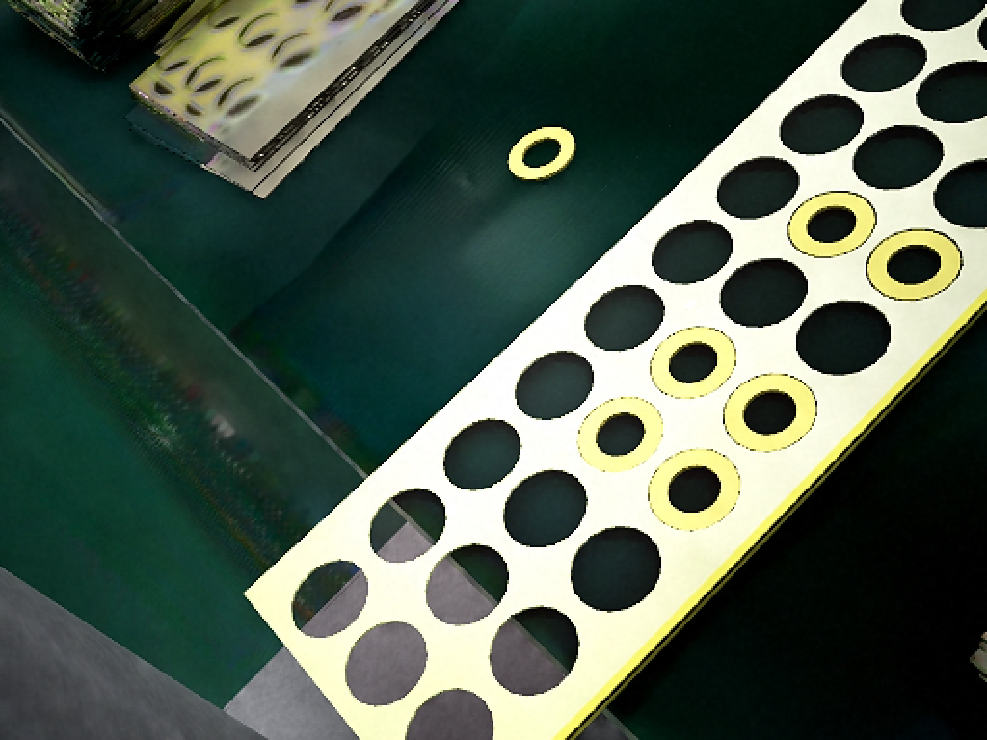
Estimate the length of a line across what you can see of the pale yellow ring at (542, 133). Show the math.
Actual size: about 2.3 cm
Edge pixels: (511, 169), (572, 138)
Size in the image = sqrt((572 - 511)^2 + (169 - 138)^2) = 68 px
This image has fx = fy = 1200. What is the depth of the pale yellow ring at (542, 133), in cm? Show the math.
Depth = focal length * actual size / size in the image = 1200 * 2.3 / 68 = 40.6 cm
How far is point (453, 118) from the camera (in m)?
0.435
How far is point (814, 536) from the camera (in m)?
0.290
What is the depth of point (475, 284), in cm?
38.2
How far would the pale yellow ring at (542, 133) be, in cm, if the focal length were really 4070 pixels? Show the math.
Depth = focal length * actual size / size in the image = 4070 * 2.3 / 68 = 137.7 cm
